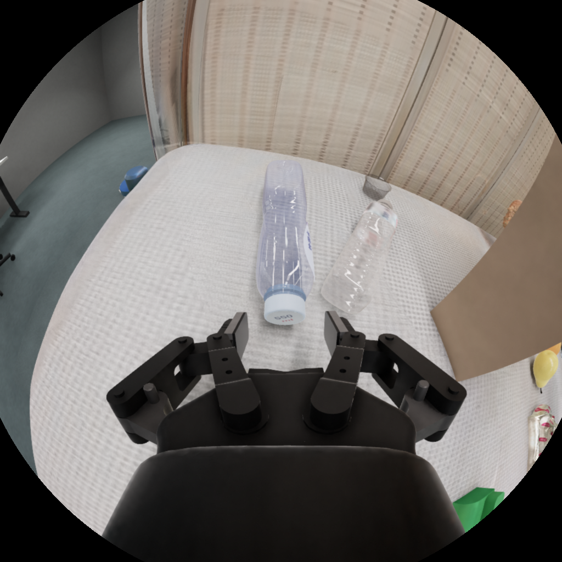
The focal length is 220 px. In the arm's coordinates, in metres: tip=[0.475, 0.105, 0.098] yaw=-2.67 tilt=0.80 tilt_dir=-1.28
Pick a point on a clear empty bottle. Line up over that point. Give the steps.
Clear empty bottle: pixel (370, 240)
Going straight down, the gripper lands at: (275, 346)
Gap right in the image ≈ 0.098 m
Gap up in the image ≈ 0.102 m
Image right, in the arm's axes = (cos(yaw), sin(yaw)) = (cos(-2.67), sin(-2.67)) = (-0.891, -0.454)
Image up, in the arm's axes = (-sin(yaw), cos(yaw)) = (0.454, -0.891)
Move = gap right * image right + gap up * image up = 0.098 * (-0.891, -0.454) + 0.102 * (0.454, -0.891) = (-0.041, -0.135) m
Goal = tip + move = (0.475, 0.105) + (-0.041, -0.135) = (0.434, -0.030) m
Length of the move = sqrt((-0.041)^2 + (-0.135)^2) = 0.141 m
Lined up already (within 0.02 m)? 0.141 >= 0.02, so no
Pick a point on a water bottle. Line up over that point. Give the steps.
Water bottle: pixel (280, 224)
Going straight down, the gripper lands at: (275, 346)
Gap right in the image ≈ -0.003 m
Gap up in the image ≈ 0.104 m
Image right, in the arm's axes = (cos(yaw), sin(yaw)) = (cos(-2.67), sin(-2.67)) = (-0.891, -0.454)
Image up, in the arm's axes = (-sin(yaw), cos(yaw)) = (0.454, -0.891)
Move = gap right * image right + gap up * image up = -0.003 * (-0.891, -0.454) + 0.104 * (0.454, -0.891) = (0.050, -0.091) m
Goal = tip + move = (0.475, 0.105) + (0.050, -0.091) = (0.525, 0.014) m
Length of the move = sqrt(0.050^2 + (-0.091)^2) = 0.104 m
Lined up already (within 0.02 m)? 0.104 >= 0.02, so no
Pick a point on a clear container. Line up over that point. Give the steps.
Clear container: pixel (377, 191)
Going straight down, the gripper lands at: (275, 346)
Gap right in the image ≈ 0.184 m
Gap up in the image ≈ 0.270 m
Image right, in the arm's axes = (cos(yaw), sin(yaw)) = (cos(-2.67), sin(-2.67)) = (-0.891, -0.454)
Image up, in the arm's axes = (-sin(yaw), cos(yaw)) = (0.454, -0.891)
Move = gap right * image right + gap up * image up = 0.184 * (-0.891, -0.454) + 0.270 * (0.454, -0.891) = (-0.041, -0.324) m
Goal = tip + move = (0.475, 0.105) + (-0.041, -0.324) = (0.434, -0.219) m
Length of the move = sqrt((-0.041)^2 + (-0.324)^2) = 0.327 m
Lined up already (within 0.02 m)? 0.327 >= 0.02, so no
